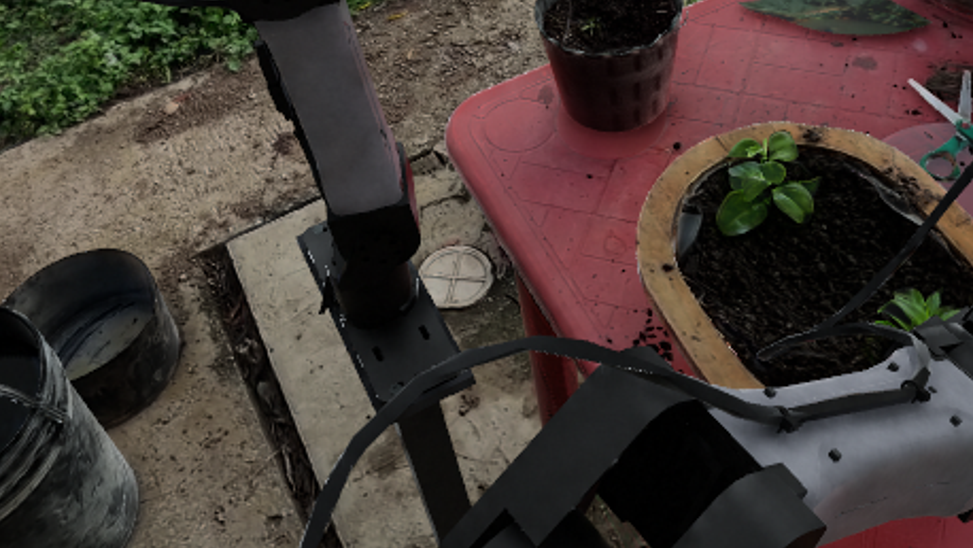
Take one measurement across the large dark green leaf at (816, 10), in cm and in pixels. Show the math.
Physical span ≈ 15.6 cm
Endpoints: (748, 10), (909, 10)
Span in pixels = 909 - 748 = 161 px
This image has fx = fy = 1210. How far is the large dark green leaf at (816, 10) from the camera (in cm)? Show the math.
Depth = focal length × physical span / span in pixels = 1210 × 15.6 / 161 = 117.2 cm
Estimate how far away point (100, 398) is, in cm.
176.5
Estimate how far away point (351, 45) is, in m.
0.797
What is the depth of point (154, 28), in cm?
251.2
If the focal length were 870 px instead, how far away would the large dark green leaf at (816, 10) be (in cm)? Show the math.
Depth = focal length × physical span / span in pixels = 870 × 15.6 / 161 = 84.3 cm
